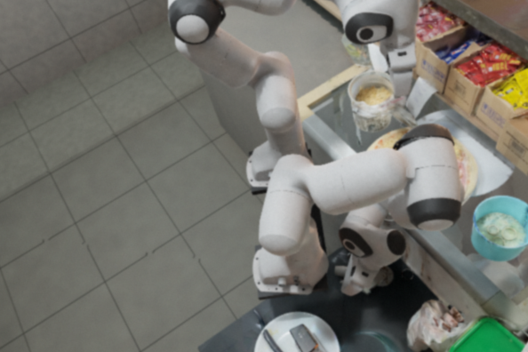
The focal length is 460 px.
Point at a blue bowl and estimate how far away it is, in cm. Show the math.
Position in the image: (524, 213)
Opposite edges: (505, 195), (505, 261)
Apparent size = 261 - 195 = 66 px
Real size ~ 18.1 cm
Depth = focal length * real size / apparent size = 460 * 18.1 / 66 = 126.2 cm
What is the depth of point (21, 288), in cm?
250.2
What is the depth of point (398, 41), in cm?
110.8
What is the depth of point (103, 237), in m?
2.60
